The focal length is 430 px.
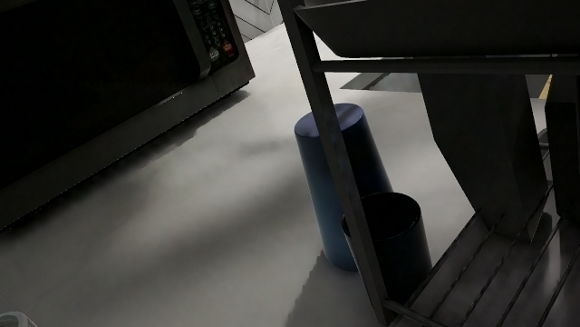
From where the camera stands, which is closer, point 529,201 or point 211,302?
point 529,201

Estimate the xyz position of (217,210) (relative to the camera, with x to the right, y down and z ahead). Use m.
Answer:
(-0.094, 0.060, 0.553)

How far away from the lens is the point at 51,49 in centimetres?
64.5

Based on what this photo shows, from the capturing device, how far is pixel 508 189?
0.316m

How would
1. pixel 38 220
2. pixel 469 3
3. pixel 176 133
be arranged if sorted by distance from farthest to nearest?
pixel 176 133 > pixel 38 220 > pixel 469 3

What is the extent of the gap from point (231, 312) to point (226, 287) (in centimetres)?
3.6

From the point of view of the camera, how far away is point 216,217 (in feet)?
1.766

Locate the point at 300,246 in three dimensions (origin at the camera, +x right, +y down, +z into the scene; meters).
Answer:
(0.011, 0.085, 0.440)

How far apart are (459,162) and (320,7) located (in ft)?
0.668

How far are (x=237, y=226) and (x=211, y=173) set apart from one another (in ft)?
0.537

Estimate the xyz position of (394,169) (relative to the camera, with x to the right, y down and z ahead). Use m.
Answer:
(0.123, 0.007, 0.506)

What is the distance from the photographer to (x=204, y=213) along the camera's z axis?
55.7 centimetres

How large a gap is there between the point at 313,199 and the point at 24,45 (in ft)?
1.681

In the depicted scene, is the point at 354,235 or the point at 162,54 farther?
the point at 162,54

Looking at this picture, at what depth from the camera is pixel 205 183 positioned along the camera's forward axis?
2.063 feet

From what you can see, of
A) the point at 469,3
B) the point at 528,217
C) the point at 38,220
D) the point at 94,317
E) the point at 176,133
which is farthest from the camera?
the point at 176,133

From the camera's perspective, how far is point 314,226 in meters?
0.461

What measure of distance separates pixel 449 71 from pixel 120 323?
15.66 inches

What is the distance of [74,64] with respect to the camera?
670mm

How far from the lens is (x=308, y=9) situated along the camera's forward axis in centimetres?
18.6

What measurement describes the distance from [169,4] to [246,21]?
645mm

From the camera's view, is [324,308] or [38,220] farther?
[38,220]

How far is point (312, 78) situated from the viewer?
21.4cm
